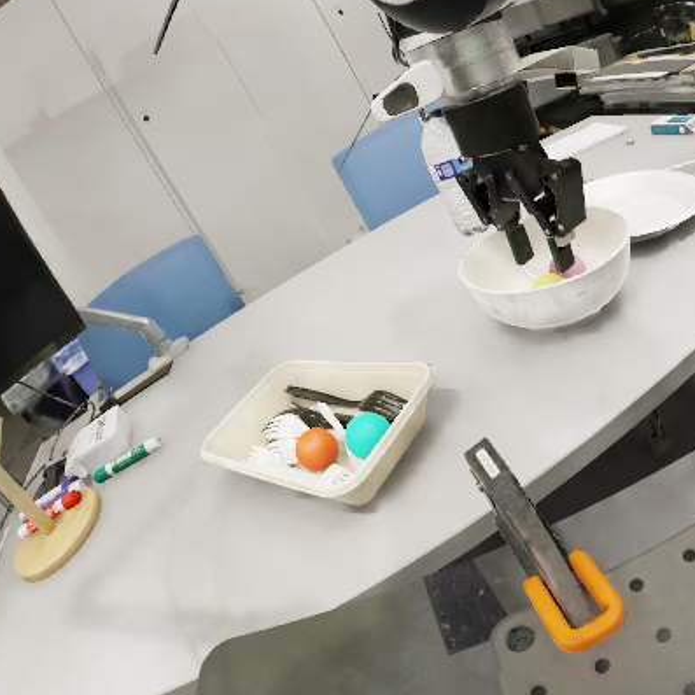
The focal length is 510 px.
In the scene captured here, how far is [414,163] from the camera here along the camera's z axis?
4.282ft

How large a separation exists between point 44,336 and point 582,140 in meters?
1.11

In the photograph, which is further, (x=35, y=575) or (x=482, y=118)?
(x=35, y=575)

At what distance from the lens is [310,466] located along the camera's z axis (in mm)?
434

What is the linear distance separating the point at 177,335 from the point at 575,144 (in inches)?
44.39

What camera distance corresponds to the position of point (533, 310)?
1.367ft

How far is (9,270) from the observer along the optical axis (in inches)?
28.20

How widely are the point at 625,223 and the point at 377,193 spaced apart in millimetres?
963

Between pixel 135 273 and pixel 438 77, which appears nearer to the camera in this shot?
pixel 438 77

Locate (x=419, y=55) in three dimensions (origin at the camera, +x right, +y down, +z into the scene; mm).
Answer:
(56, -227, 347)

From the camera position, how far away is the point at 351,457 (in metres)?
0.44

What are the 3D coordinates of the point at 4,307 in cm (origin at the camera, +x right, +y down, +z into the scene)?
(-58.3, -7.5, 72.7)

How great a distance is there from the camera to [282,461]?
0.47 metres

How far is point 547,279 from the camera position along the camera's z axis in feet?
1.50

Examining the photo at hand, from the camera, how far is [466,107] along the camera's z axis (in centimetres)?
36.2

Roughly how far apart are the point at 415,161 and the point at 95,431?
1.04 meters

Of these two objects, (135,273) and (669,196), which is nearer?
(669,196)

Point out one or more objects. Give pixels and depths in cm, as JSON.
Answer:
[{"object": "beige tray", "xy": [365, 373], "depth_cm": 48.5}, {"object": "white rectangular sheet", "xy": [604, 132], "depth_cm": 92.0}, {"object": "wooden mug tree stand", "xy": [60, 547], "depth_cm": 52.6}]
